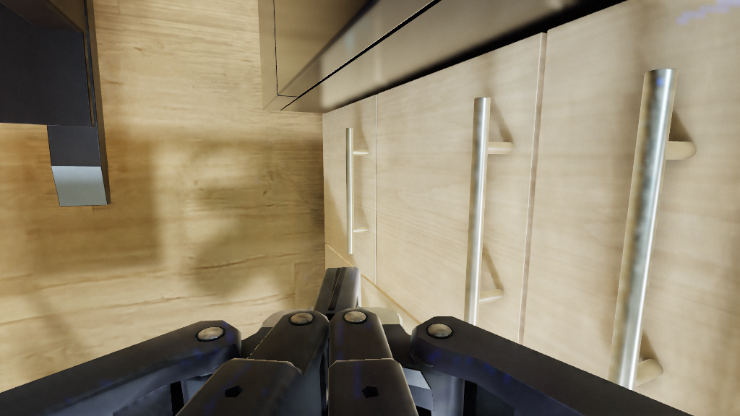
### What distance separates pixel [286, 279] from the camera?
Around 90.1 cm.

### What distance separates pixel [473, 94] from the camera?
Around 32.2 cm.

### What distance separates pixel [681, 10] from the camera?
Around 17.6 cm.

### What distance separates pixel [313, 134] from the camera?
Around 87.4 cm.

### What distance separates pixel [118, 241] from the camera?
Around 73.8 cm.

